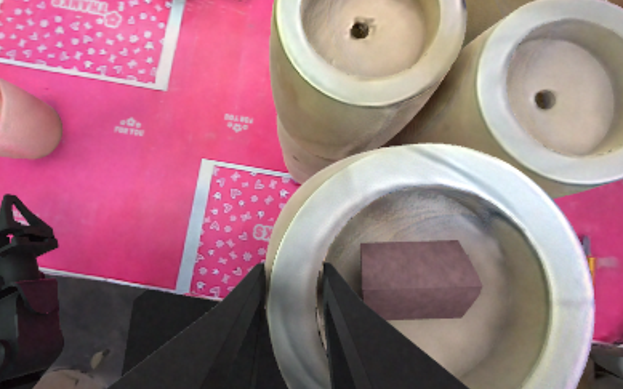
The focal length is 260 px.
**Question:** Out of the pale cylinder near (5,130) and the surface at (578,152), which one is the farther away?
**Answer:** It's the pale cylinder near (5,130).

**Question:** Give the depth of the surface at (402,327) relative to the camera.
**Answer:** About 11.4 cm.

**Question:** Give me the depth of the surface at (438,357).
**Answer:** About 11.4 cm.

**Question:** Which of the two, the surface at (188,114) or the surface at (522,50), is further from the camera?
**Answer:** The surface at (188,114) lies farther out.

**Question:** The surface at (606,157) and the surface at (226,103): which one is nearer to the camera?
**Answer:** The closer one is the surface at (606,157).

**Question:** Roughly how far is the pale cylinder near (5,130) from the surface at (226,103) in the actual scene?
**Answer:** Looks like 37.3 cm.

